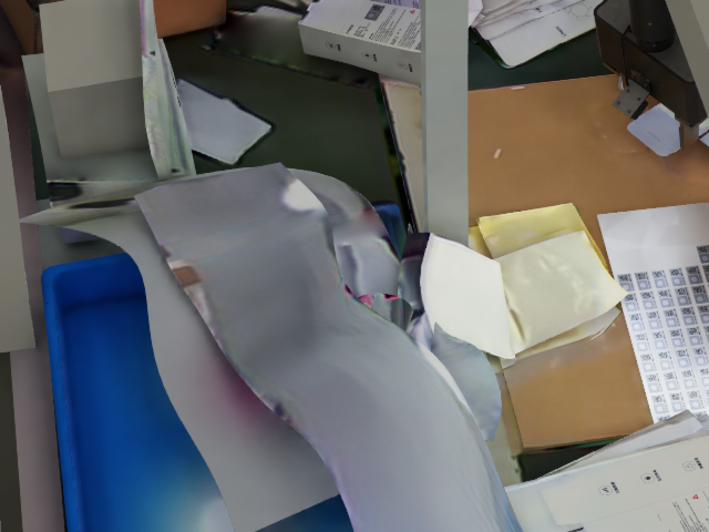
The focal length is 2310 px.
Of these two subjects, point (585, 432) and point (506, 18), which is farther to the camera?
point (506, 18)

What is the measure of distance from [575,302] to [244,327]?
360mm

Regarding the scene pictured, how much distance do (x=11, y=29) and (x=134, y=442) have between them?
25.11 inches

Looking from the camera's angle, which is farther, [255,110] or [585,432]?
[255,110]

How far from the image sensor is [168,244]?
7.604 feet

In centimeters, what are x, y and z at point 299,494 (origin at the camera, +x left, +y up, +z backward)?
(5.1, -21.4, -216.5)

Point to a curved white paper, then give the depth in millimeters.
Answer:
(441,274), 2334 millimeters

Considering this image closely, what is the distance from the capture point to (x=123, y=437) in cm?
229.9

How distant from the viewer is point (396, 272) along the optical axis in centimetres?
232.2

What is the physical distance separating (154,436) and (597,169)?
23.05 inches

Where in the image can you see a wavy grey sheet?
[373, 410]

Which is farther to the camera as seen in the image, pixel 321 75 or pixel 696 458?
pixel 321 75

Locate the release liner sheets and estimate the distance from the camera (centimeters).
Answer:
(561, 256), 241.4 centimeters

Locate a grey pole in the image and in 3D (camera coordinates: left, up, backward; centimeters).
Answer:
(451, 68), at (-9.2, 18.7, -218.8)

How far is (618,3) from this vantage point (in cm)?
241.6

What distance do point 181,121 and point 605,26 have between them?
475mm

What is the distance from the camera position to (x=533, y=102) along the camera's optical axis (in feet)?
8.52

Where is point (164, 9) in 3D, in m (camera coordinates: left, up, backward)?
(0.219, 0.295, -2.660)

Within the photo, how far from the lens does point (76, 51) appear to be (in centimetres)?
245.7

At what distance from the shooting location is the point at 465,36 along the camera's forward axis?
7.087ft

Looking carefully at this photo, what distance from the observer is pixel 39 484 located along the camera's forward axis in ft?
7.42
